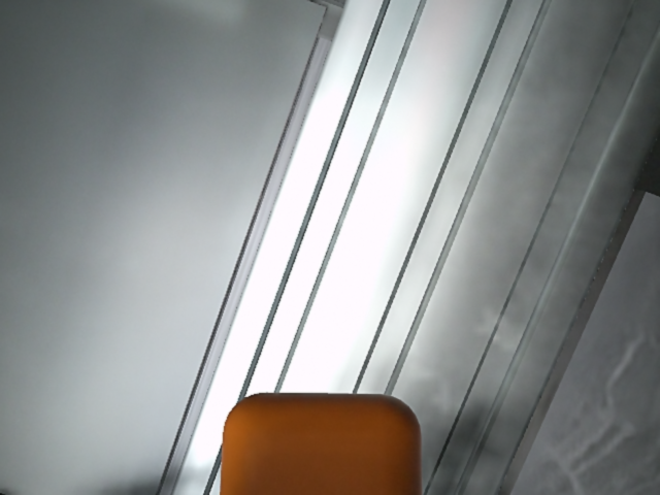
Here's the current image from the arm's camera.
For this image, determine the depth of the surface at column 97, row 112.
20.1 centimeters
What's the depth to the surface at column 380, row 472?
8.3 centimeters
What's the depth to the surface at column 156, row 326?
21.0 centimeters
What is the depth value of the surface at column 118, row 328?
21.1 centimeters
